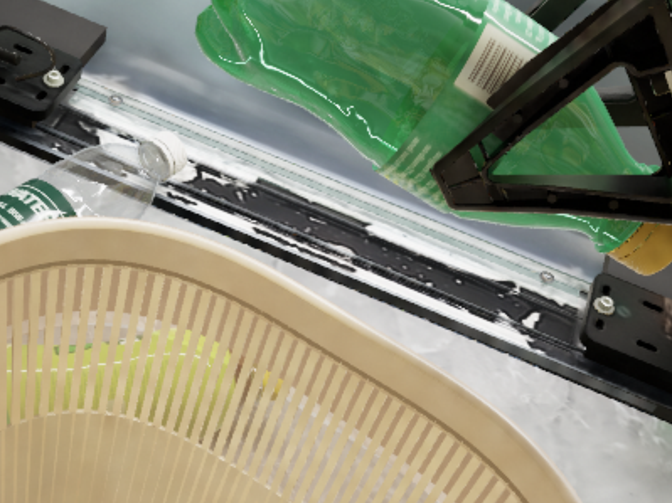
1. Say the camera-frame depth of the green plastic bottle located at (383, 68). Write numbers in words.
twelve inches
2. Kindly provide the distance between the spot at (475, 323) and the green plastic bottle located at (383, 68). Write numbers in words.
twenty inches
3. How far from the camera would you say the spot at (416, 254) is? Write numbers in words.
thirty-three inches
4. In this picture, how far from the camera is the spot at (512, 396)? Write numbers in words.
thirty inches
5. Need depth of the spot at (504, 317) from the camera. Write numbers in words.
thirty-two inches
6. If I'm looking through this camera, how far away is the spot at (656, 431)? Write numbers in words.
thirty-one inches
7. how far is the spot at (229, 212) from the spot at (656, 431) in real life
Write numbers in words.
thirteen inches
